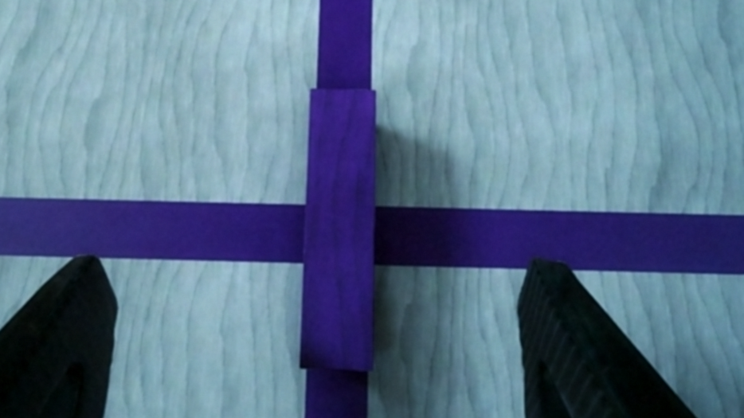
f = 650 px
Q1. Is the surface at (367,201) inside 5 centimeters of the manipulator's finger tips?
(A) No
(B) Yes
A1. B

Q2. I need to line up with the surface at (621,149). How far sideways?
(A) 7.3 centimeters right
(B) 7.3 centimeters left
A2. A

Q3. distance from fingertips to the surface at (641,156)?
(A) 9.8 centimeters
(B) 4.6 centimeters
A3. A

Q4. The surface at (621,149) is how far from the camera?
(A) 8.3 centimeters
(B) 16.0 centimeters
A4. B

